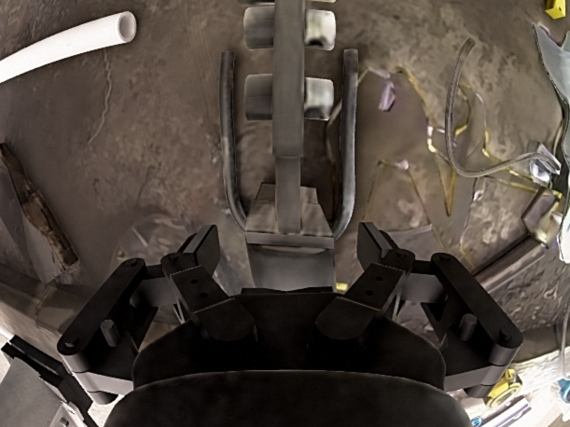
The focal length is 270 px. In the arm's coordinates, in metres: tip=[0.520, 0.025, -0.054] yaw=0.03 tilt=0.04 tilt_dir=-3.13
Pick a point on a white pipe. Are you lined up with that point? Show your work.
White pipe: pixel (48, 50)
Where the gripper would land: (289, 219)
Offset right in the image: about -0.265 m
Offset up in the image: about 0.178 m
Image right, in the arm's axes = (cos(yaw), sin(yaw)) = (cos(0.03), sin(0.03)) = (1.000, 0.030)
Image up, in the arm's axes = (-sin(yaw), cos(yaw)) = (-0.030, 1.000)
Move = offset right * image right + offset up * image up = -0.265 * (1.000, 0.030) + 0.178 * (-0.030, 1.000) = (-0.270, 0.170) m
Target = tip + move = (0.520, 0.025) + (-0.270, 0.170) = (0.250, 0.195) m
Distance to move = sqrt((-0.270)^2 + 0.170^2) = 0.319 m
Lined up (within 0.02 m)? 0.319 >= 0.02, so no
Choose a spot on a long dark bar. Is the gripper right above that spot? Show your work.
Long dark bar: pixel (507, 269)
Where the gripper would land: (289, 219)
Offset right in the image: about 0.248 m
Offset up in the image: about -0.083 m
Image right, in the arm's axes = (cos(yaw), sin(yaw)) = (cos(0.03), sin(0.03)) = (1.000, 0.030)
Image up, in the arm's axes = (-sin(yaw), cos(yaw)) = (-0.030, 1.000)
Move = offset right * image right + offset up * image up = 0.248 * (1.000, 0.030) + (-0.083) * (-0.030, 1.000) = (0.250, -0.076) m
Target = tip + move = (0.520, 0.025) + (0.250, -0.076) = (0.770, -0.051) m
Distance to move = sqrt(0.250^2 + (-0.076)^2) = 0.261 m
Lined up (within 0.02 m)? 0.261 >= 0.02, so no
